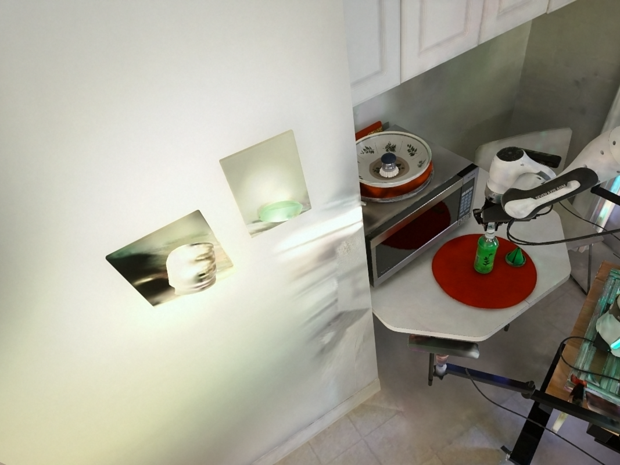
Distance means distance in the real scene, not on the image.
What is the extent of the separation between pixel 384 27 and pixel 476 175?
2.340ft

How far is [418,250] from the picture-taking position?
1.710m

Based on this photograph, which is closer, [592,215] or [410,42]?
[410,42]

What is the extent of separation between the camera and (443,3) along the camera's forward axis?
4.291ft

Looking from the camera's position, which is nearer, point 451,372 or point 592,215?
point 451,372

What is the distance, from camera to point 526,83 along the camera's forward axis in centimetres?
225.9

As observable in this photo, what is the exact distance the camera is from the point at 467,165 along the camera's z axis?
5.428 ft

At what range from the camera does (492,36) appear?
151.5 centimetres

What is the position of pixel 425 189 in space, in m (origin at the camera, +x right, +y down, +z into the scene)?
(0.436, -0.159, 1.597)

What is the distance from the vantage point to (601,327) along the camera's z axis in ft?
4.410

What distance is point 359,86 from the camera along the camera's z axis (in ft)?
4.329

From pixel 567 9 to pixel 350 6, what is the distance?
133.4 cm

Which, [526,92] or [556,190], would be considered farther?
[526,92]

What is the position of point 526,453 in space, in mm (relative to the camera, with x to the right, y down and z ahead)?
(877, 894, 1738)

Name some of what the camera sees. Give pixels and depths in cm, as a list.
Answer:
- green bottle [488,258]: 158.7 cm
- red placemat [459,276]: 166.4 cm

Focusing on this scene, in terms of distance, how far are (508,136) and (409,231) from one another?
1.356 m

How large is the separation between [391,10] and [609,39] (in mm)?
1199

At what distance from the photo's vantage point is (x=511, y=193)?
119.8cm
